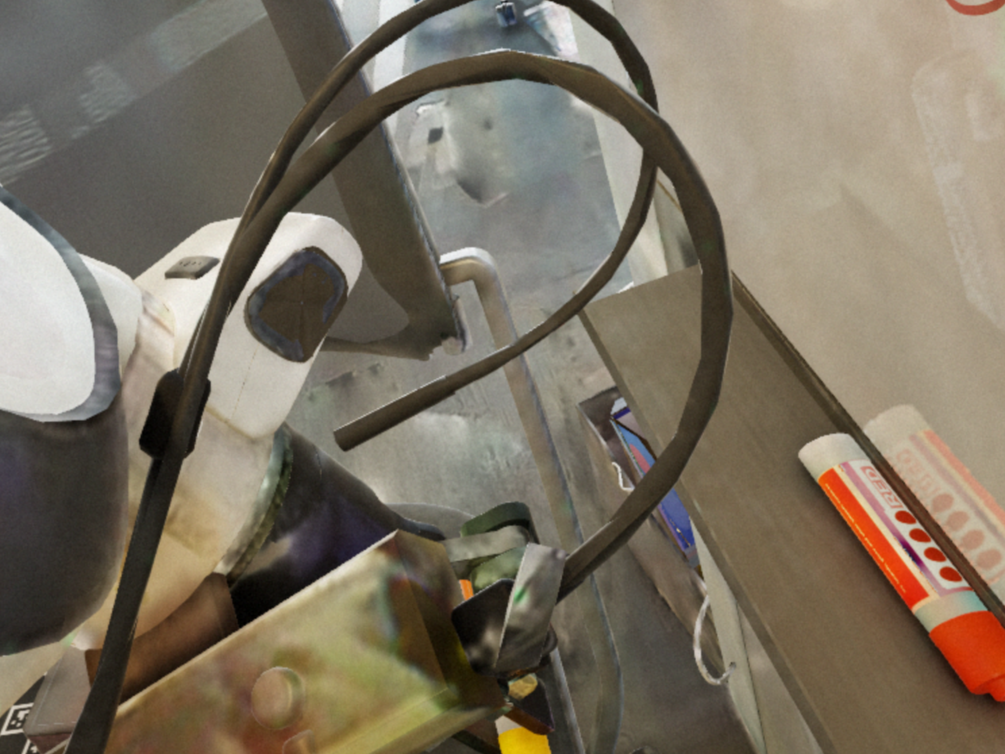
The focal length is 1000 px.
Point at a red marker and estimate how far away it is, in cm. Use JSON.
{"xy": [952, 596], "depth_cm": 36.1}
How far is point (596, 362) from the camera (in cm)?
180.6
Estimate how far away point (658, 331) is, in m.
0.52
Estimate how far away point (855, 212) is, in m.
0.34
